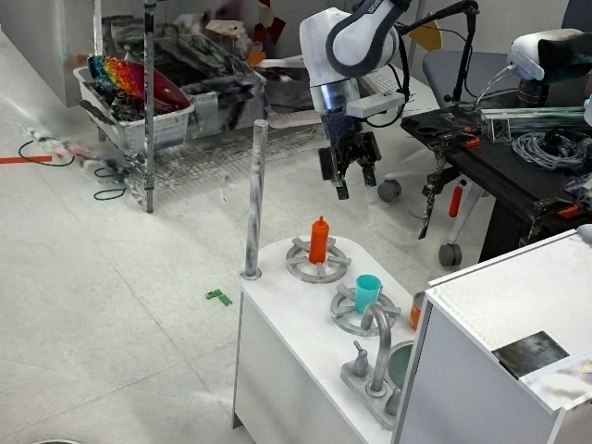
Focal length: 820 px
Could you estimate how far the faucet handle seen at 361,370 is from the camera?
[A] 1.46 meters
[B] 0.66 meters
A
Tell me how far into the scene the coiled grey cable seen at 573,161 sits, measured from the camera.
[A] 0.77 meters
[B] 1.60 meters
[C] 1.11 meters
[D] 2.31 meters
B
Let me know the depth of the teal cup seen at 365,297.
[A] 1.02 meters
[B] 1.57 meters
B
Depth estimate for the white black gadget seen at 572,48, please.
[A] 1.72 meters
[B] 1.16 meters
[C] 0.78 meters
A
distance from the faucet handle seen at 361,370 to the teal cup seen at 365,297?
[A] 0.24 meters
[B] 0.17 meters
B
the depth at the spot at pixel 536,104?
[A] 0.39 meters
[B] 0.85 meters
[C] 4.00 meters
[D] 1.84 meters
D
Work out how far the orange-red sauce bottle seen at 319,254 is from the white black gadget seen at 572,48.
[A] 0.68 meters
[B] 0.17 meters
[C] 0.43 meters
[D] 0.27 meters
A
